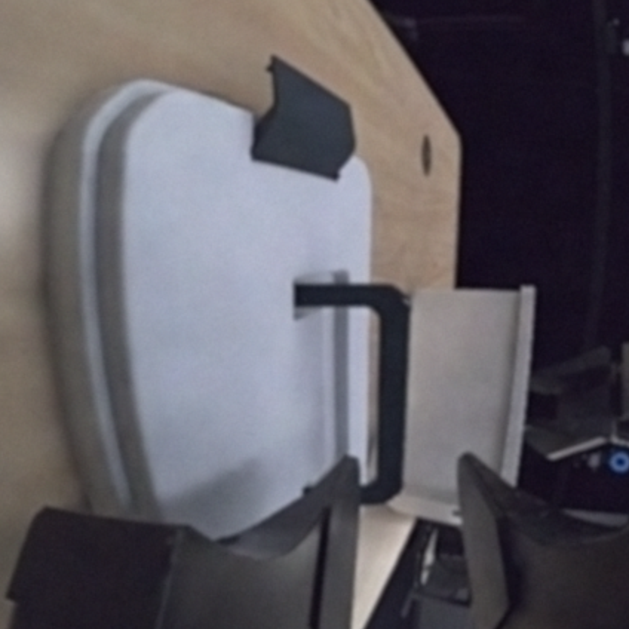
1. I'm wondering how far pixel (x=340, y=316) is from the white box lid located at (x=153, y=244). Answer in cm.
13.5 cm.
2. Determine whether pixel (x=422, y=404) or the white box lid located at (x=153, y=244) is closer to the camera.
The white box lid located at (x=153, y=244).
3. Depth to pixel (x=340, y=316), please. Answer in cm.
22.7 cm.
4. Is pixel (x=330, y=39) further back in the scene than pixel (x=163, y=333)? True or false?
True.
